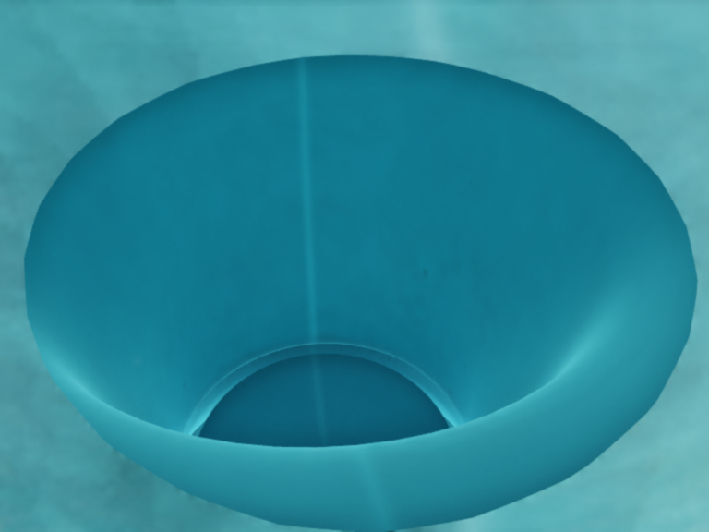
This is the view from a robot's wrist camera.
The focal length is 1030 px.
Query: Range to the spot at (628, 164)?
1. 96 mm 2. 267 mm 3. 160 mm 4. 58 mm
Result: 4.
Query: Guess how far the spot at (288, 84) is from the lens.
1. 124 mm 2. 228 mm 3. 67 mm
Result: 3.
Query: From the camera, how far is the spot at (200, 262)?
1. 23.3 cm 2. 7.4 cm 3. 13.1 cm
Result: 2.
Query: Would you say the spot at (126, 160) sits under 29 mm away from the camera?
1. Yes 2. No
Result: 2.
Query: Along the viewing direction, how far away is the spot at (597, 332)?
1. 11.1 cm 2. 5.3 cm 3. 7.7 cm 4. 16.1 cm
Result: 2.
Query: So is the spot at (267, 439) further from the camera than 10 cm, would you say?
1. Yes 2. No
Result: 2.
